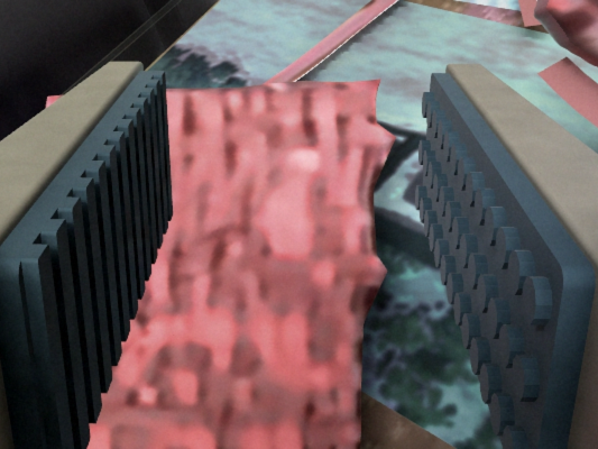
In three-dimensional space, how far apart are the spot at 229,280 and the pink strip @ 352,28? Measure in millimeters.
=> About 109 millimeters apart.
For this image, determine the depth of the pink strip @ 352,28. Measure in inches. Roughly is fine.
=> It's about 10 inches away.
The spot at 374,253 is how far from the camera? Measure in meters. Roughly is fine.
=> 0.19 meters from the camera.
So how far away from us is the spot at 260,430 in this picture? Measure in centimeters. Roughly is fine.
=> It's about 18 centimeters away.
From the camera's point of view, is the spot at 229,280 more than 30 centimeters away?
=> No.
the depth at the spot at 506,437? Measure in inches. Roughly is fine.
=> Looks like 2 inches.
